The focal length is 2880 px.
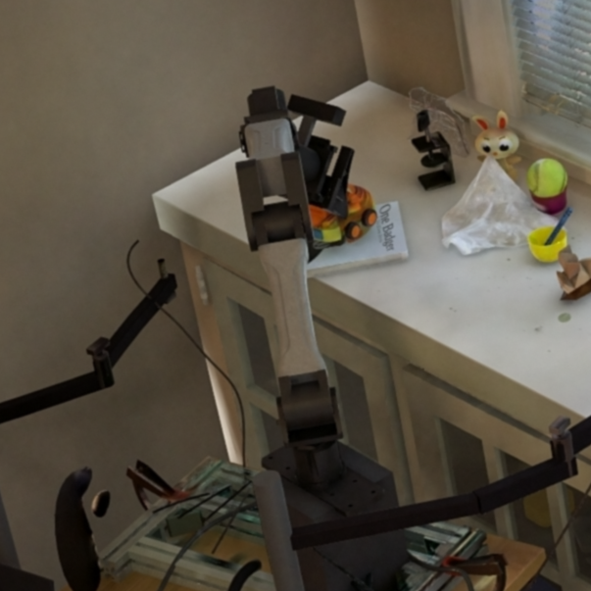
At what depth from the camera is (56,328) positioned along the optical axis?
15.413 ft

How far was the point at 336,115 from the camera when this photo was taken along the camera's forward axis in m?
4.306

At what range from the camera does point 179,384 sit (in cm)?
489.2

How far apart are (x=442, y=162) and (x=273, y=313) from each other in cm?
36.2

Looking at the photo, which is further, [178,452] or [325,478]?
[178,452]

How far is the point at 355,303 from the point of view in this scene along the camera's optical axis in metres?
4.346

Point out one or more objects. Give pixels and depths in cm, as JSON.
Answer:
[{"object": "white crumpled sheet", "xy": [490, 203], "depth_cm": 445.6}, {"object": "tennis ball", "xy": [547, 176], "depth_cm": 441.3}, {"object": "black clamp", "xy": [435, 179], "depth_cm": 460.2}, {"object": "pink cup", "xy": [545, 207], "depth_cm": 444.0}]

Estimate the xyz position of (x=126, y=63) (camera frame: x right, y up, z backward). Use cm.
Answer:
(-27.0, 37.2, -461.7)

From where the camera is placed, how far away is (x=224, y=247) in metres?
4.609

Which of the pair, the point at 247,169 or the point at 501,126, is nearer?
the point at 247,169

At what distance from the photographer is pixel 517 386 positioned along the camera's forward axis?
4.073 m

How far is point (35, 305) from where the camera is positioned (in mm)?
4658

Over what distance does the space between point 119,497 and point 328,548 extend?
1.034m

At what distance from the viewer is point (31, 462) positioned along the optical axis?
474.9 cm

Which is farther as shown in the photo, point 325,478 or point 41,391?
point 41,391

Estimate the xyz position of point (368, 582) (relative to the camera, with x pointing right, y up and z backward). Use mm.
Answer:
(100, -394, -3956)

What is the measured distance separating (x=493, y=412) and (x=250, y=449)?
809 mm

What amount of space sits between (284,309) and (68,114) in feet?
2.591
